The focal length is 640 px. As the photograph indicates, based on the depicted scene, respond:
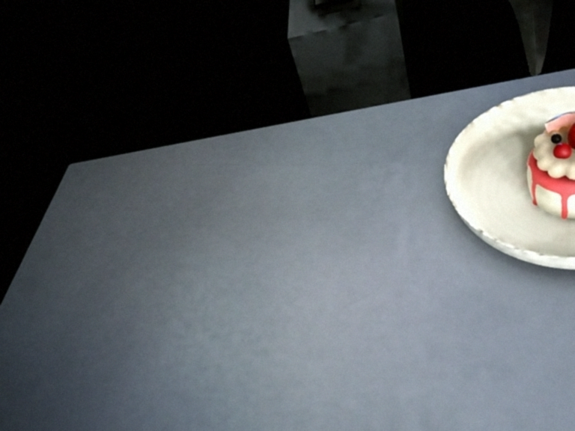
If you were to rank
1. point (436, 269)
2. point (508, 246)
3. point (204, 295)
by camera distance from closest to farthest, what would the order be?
point (508, 246), point (436, 269), point (204, 295)

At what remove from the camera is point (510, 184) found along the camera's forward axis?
0.529m

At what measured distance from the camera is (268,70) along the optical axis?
2.222 meters

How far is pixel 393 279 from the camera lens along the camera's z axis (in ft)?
1.630

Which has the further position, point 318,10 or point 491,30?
point 491,30

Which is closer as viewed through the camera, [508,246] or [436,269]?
[508,246]

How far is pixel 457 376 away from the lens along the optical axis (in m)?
0.426

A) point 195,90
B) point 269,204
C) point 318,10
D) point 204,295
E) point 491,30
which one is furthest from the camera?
point 195,90

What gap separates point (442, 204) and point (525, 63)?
1.506 meters

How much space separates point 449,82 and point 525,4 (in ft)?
4.901

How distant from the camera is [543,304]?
0.447 metres

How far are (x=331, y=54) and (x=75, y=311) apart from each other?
46.3 cm

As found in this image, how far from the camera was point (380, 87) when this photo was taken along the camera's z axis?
85.8cm

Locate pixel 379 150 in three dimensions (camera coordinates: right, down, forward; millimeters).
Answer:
(89, -63, 608)

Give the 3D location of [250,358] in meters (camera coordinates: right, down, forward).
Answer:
(-0.028, 0.109, 0.481)

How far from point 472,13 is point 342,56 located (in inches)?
58.37

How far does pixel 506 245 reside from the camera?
45.3 cm

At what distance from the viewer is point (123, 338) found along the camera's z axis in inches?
20.85

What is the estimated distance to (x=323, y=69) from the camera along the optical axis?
841mm

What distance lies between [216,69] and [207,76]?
0.048 metres

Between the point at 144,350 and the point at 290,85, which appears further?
the point at 290,85

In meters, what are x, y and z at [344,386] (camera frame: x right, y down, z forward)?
(0.040, 0.120, 0.444)

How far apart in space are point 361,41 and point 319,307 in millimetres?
436
